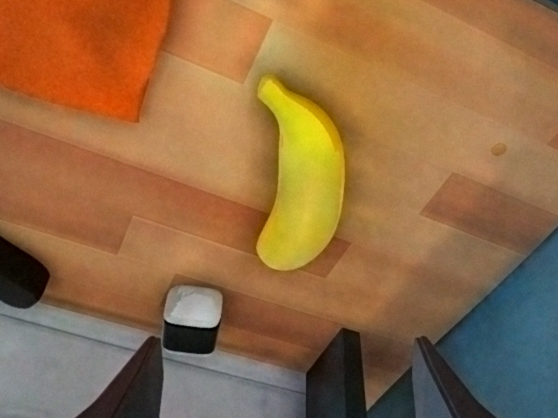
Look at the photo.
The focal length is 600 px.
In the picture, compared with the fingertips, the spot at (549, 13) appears higher.
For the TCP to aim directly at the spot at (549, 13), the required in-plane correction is 10 cm to the right and 8 cm up.
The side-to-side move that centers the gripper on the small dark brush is 14 cm to the left.
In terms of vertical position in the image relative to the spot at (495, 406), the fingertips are further up.
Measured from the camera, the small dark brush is 30 cm away.
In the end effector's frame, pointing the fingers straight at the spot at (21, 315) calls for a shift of 15 cm to the left and 8 cm down.
